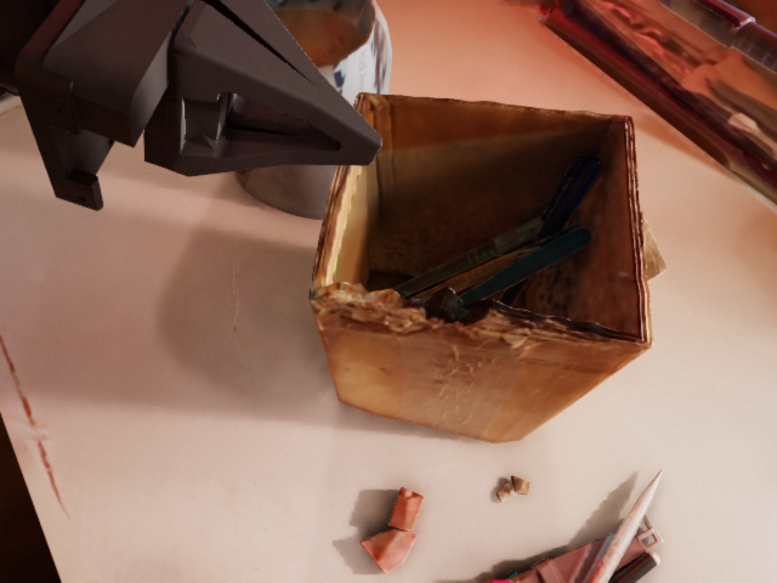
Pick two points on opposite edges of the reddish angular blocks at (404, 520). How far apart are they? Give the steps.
Actual size ≈ 4.4 cm
Opposite edges: (374, 562), (423, 496)
Size in the image = sqrt((423 - 374)^2 + (562 - 496)^2) = 82 px
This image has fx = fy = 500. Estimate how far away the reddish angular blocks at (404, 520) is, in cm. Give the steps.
Distance = focal length * actual size / size in the image = 500 * 4.4 / 82 = 26.8 cm
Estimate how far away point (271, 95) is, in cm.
16.6
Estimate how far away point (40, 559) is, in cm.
92.8
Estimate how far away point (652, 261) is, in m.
0.189
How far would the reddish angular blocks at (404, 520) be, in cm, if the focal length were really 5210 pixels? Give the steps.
Distance = focal length * actual size / size in the image = 5210 * 4.4 / 82 = 279.6 cm
